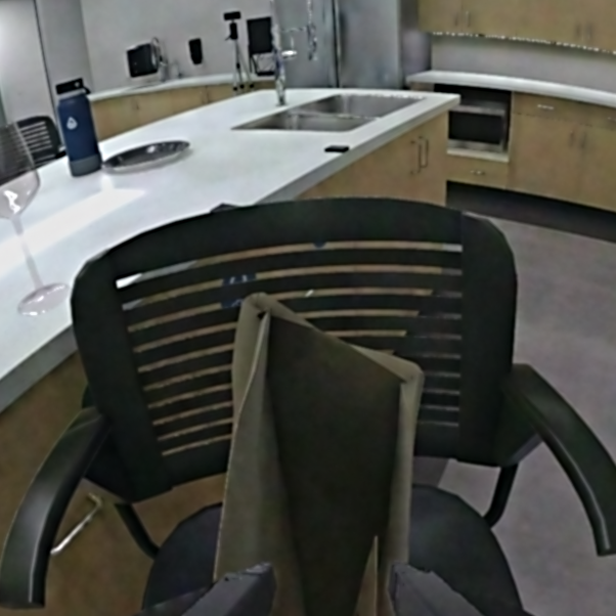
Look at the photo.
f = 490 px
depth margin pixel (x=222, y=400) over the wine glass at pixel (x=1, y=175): 0.12 m
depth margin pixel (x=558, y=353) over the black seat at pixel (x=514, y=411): 1.29 m
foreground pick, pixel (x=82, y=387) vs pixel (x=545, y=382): pixel (x=545, y=382)
